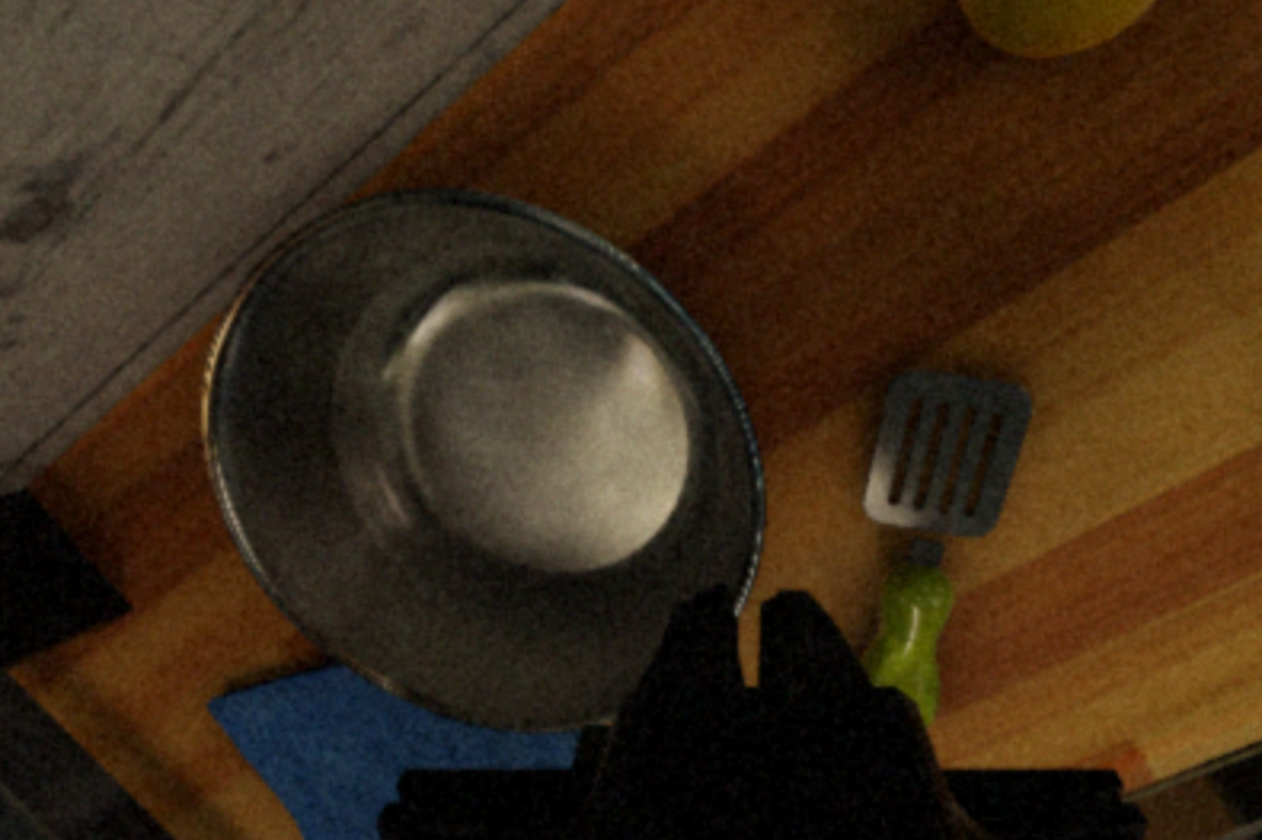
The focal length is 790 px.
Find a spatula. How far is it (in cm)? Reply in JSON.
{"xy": [1008, 400], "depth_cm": 18.0}
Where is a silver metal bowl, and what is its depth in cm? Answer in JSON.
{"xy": [397, 461], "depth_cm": 21.0}
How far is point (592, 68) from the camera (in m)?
0.175
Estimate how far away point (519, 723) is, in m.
0.182
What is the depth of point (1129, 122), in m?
0.166
